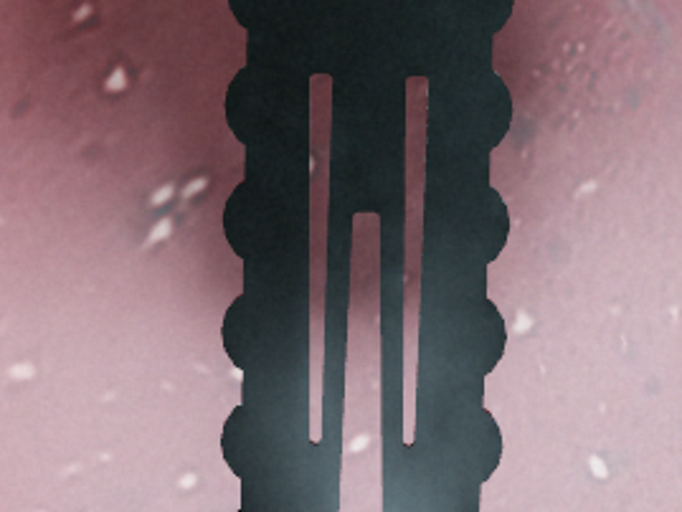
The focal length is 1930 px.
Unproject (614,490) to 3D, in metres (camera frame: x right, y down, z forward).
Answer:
(0.039, 0.034, 0.277)

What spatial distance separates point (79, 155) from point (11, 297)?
23 mm

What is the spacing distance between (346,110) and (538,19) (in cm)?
8.8

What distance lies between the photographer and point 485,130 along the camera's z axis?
18.5 cm

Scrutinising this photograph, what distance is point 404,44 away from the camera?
0.607 ft

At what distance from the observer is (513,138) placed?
0.883ft

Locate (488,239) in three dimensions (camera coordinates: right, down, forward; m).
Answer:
(0.014, -0.002, 0.186)

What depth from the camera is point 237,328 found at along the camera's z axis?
0.187 meters

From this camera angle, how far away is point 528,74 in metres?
0.268

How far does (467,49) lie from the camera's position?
0.185 meters

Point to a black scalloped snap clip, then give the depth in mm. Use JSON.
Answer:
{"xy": [470, 115], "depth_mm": 185}

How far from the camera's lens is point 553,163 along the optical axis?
0.885 ft

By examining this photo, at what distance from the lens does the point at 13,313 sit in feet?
0.901
